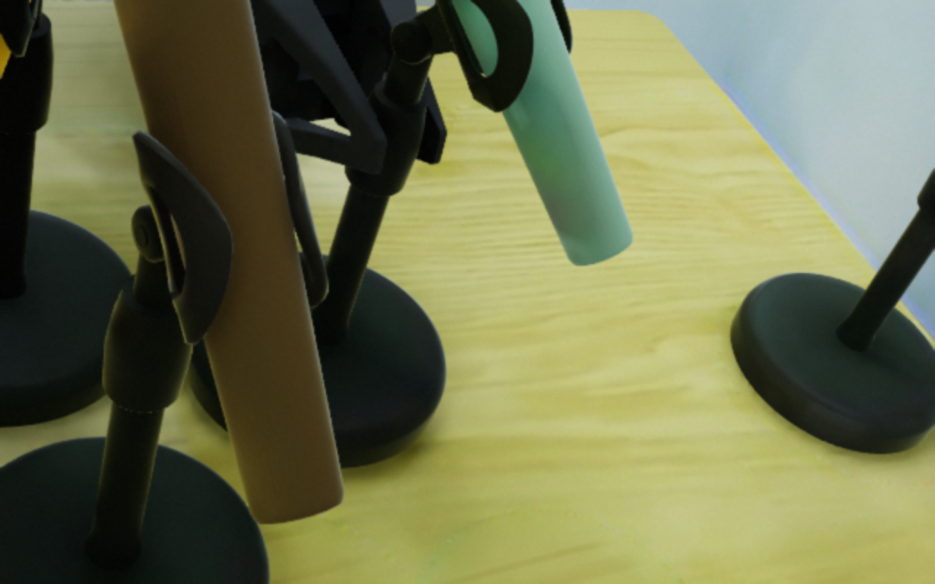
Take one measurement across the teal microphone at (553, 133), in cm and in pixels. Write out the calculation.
True size ≈ 2.6 cm
Edges: (517, 146), (592, 119)
Size in pixels = √((592 − 517)² + (146 − 119)²) = 80 px
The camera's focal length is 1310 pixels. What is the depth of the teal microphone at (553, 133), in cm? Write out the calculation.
Depth = focal length × true size / size in pixels = 1310 × 2.6 / 80 = 42.6 cm
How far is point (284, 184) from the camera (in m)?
0.319
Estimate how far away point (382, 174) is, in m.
0.471
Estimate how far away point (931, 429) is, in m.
0.633
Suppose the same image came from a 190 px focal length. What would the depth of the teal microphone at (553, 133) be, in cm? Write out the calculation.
Depth = focal length × true size / size in pixels = 190 × 2.6 / 80 = 6.2 cm
